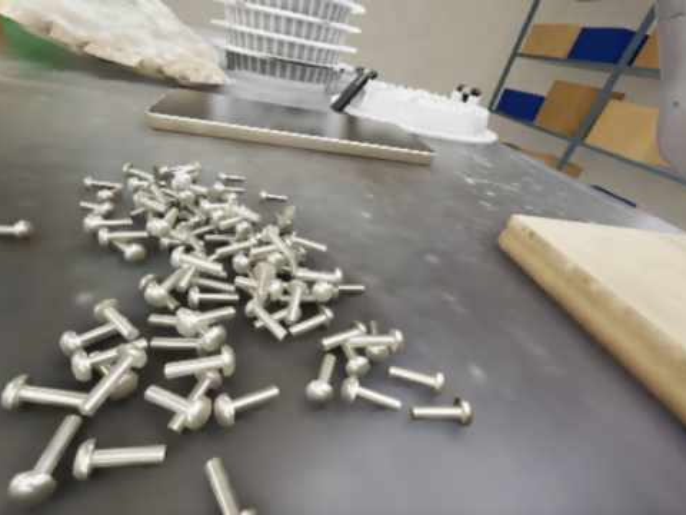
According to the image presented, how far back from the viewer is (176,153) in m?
0.143

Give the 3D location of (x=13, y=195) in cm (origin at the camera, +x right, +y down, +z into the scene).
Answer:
(-10.0, -1.9, 9.0)

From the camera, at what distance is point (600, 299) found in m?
0.095

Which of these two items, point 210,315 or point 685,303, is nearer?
point 210,315

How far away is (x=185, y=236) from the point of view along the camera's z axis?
0.264 feet

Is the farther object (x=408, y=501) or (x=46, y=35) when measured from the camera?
(x=46, y=35)

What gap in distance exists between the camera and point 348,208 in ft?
0.441

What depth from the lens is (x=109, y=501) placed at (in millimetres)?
41

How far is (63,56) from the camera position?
27.6 cm

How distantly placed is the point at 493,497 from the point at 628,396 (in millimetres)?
49

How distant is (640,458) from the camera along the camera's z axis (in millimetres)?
68

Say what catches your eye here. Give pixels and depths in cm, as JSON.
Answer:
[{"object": "heaped screw", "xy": [103, 457], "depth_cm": 4.1}, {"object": "black phone", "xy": [363, 143], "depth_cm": 19.4}]

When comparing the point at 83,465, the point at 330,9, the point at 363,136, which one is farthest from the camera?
the point at 330,9

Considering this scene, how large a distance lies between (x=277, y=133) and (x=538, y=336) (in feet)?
0.501

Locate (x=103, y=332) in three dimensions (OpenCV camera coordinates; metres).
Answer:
(-0.045, 0.014, 0.057)

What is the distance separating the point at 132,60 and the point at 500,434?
0.316m

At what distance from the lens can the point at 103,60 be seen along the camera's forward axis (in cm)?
23.0

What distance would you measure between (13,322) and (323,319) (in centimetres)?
6.1
